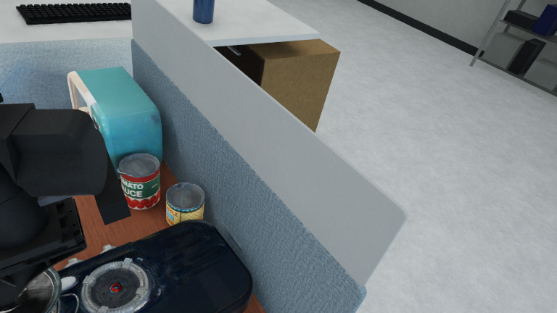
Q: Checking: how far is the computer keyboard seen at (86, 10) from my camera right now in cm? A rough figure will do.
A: 117cm.
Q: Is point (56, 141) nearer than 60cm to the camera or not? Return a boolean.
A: True
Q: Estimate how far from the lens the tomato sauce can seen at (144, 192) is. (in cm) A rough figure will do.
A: 61cm.
